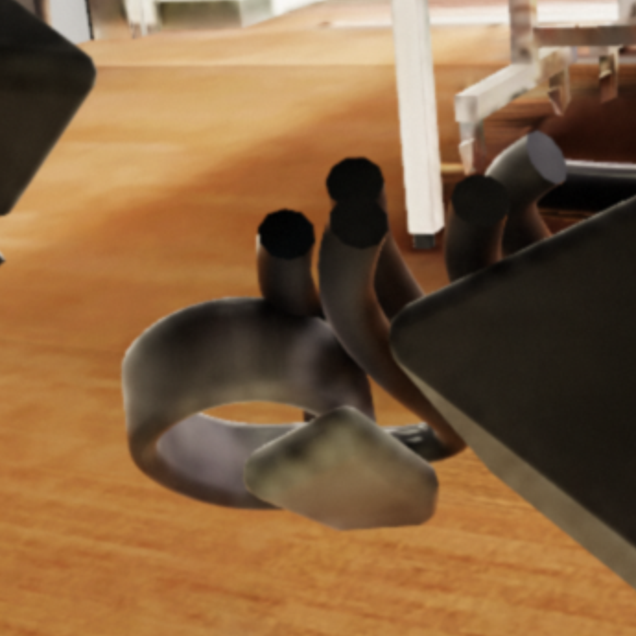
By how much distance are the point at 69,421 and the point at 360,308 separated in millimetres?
1728

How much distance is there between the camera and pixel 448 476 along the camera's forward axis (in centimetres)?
163.4

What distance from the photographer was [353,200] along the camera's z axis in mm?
182

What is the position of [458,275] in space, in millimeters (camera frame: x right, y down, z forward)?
(20, -6, 197)

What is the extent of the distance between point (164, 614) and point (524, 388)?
1268mm

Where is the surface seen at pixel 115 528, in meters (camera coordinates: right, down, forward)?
(-0.232, 0.240, 1.581)

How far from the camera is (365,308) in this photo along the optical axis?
198 millimetres

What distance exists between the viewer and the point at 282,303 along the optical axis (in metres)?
0.200

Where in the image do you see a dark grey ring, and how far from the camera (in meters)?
[305, 373], 0.201 meters

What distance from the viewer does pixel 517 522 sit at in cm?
151.7

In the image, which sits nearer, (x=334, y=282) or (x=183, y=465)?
(x=334, y=282)

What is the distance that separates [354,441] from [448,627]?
118.0 centimetres

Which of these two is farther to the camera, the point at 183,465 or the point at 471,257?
the point at 183,465

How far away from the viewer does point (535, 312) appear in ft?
0.571

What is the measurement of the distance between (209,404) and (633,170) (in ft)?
0.239

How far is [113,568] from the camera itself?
149.3 cm

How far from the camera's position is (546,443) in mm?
173
